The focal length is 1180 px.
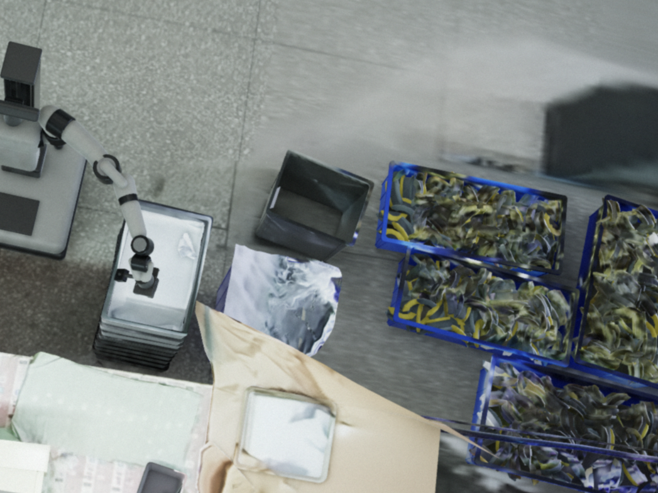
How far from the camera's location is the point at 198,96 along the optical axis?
5.241m

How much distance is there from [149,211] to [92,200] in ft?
2.719

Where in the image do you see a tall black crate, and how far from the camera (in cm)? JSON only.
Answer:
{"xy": [350, 191], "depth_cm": 502.3}

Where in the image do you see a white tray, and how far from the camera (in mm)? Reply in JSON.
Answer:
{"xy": [270, 438], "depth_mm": 4182}

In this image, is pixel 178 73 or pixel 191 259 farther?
pixel 178 73

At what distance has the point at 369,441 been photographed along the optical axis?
426.7cm

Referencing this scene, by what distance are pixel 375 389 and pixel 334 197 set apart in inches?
33.40

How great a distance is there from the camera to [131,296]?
164.90 inches

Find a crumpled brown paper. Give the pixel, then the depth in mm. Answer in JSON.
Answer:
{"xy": [220, 484], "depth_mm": 4075}

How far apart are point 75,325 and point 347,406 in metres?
1.280

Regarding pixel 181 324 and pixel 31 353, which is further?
pixel 31 353

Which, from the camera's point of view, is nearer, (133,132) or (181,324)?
(181,324)

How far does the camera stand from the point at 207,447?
411.0 centimetres

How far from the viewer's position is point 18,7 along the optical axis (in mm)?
5153

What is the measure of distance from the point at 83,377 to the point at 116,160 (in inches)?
30.87

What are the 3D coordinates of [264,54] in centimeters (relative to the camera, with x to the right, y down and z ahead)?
(-29.1, -87.3, 536.7)

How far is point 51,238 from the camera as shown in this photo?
186.22 inches

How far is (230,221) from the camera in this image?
201.76 inches

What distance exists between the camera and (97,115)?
510.9cm

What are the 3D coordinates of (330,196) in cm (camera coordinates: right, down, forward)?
(0.5, -21.8, 513.9)
